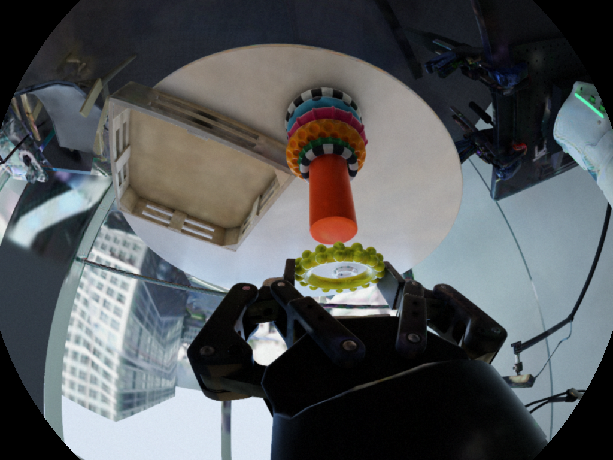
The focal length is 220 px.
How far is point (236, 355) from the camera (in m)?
0.066
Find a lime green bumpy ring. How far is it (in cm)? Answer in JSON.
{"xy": [360, 256], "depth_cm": 13.0}
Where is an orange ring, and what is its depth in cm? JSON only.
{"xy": [349, 134], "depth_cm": 20.4}
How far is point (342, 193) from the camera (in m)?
0.178
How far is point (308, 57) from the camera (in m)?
0.213
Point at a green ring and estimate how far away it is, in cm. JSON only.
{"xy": [306, 150], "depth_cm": 21.0}
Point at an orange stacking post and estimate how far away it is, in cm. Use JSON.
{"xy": [340, 208], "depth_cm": 16.8}
